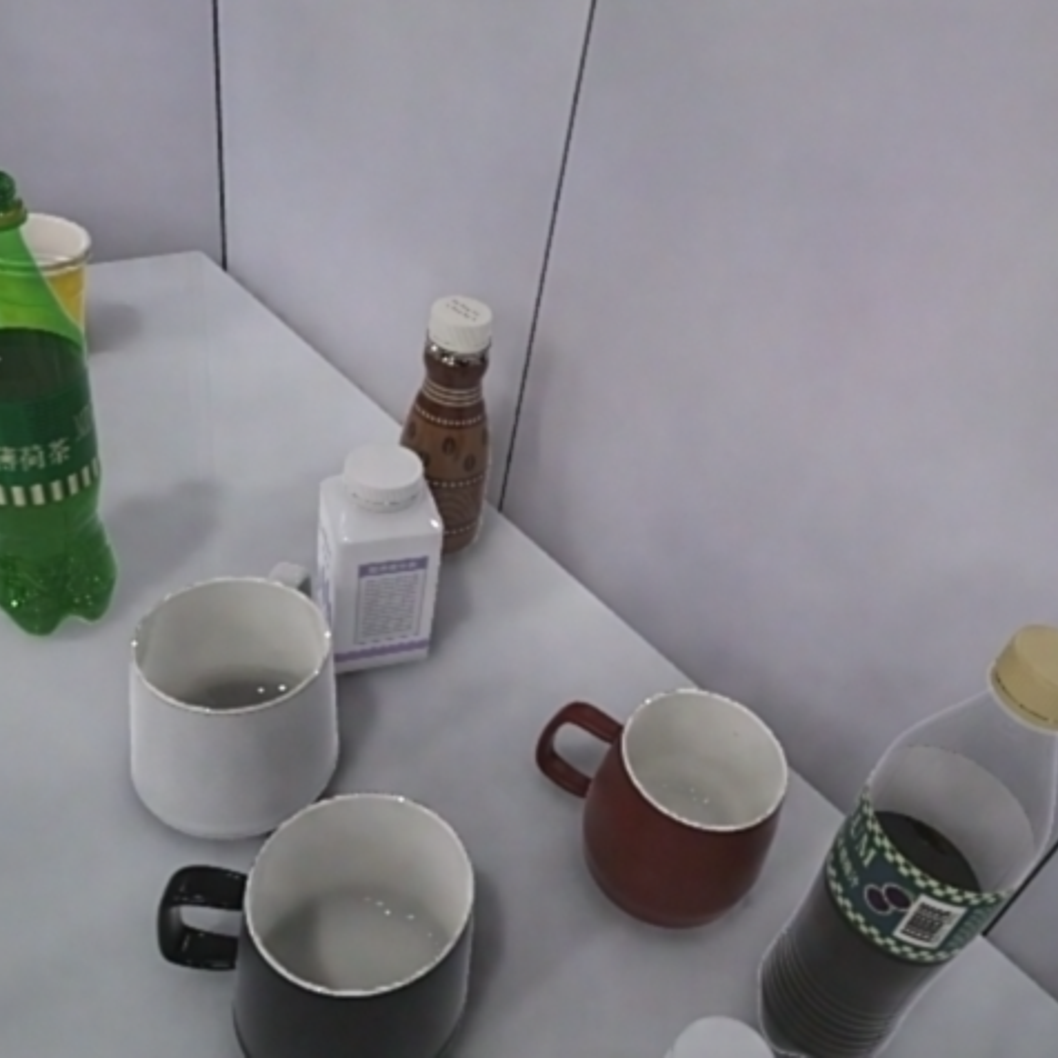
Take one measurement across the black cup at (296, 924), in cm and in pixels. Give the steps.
Physical span ≈ 12.0 cm
Endpoints: (156, 924), (472, 924)
Span in the image = 472 - 156 = 316 px
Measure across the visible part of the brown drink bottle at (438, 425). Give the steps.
Physical span ≈ 5.1 cm
Endpoints: (402, 425), (488, 425)
Span in the image = 488 - 402 = 86 px
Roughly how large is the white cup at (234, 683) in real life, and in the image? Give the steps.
Physical span ≈ 12.0 cm
Endpoints: (234, 576), (234, 837)
Span in the image = 837 - 576 = 261 px
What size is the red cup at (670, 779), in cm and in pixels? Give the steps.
Physical span ≈ 10.4 cm
Endpoints: (635, 707), (733, 910)
Span in the image = sqrt((733 - 635)^2 + (910 - 707)^2) = 225 px
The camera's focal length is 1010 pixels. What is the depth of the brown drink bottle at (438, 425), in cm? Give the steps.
Distance from the camera = focal length * physical span / span in the image = 1010 * 5.1 / 86 = 59.9 cm
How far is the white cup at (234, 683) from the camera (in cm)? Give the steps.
Distance from the camera = focal length * physical span / span in the image = 1010 * 12.0 / 261 = 46.4 cm
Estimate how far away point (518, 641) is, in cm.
60.7
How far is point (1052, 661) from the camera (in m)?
0.313
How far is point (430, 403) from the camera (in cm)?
58.5
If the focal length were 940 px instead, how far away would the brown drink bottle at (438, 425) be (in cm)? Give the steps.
Distance from the camera = focal length * physical span / span in the image = 940 * 5.1 / 86 = 55.7 cm
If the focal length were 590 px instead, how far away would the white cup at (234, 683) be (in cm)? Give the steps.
Distance from the camera = focal length * physical span / span in the image = 590 * 12.0 / 261 = 27.1 cm
